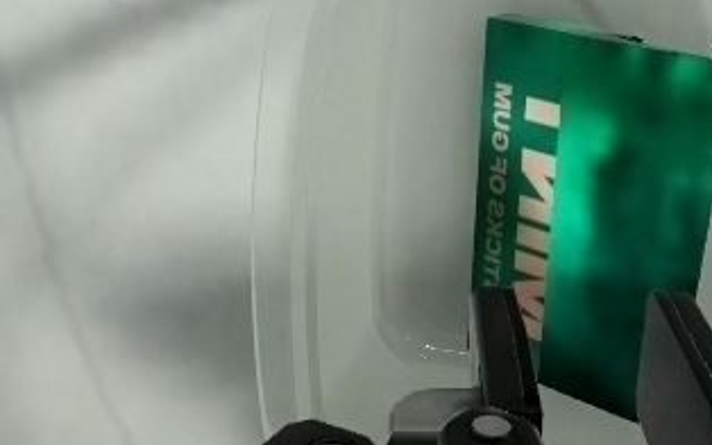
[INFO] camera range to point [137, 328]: 0.330 meters
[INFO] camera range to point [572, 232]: 0.265 meters
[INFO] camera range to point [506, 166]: 0.273 meters
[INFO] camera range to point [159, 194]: 0.312 meters
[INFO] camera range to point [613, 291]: 0.262 meters
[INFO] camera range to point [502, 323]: 0.155 meters
